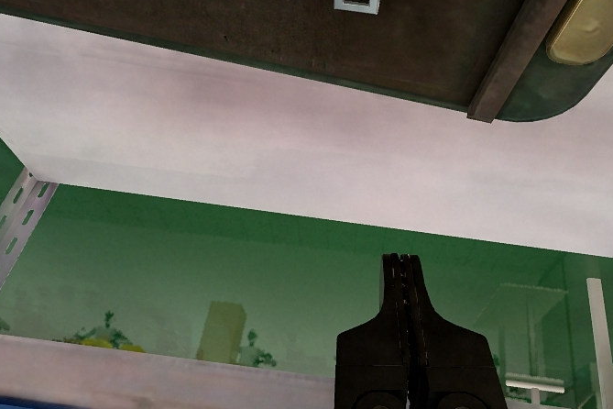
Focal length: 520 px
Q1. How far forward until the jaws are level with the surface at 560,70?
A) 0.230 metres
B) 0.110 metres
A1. A

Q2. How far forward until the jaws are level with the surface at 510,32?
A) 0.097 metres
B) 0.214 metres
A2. B

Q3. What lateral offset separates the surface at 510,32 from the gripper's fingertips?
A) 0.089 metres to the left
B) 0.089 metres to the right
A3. B

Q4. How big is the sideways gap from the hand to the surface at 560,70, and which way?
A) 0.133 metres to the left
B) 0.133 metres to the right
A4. B

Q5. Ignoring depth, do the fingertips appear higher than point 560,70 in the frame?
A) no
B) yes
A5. A

